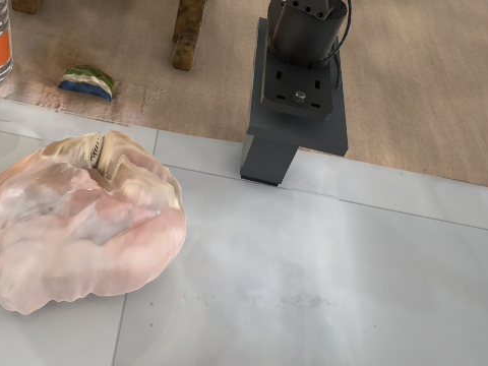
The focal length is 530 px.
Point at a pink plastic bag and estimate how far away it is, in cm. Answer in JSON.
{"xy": [47, 250], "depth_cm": 45.9}
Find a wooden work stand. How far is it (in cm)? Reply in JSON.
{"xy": [190, 31], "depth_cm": 85.5}
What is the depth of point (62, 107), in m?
0.736
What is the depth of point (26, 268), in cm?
44.9
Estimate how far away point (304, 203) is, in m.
0.695
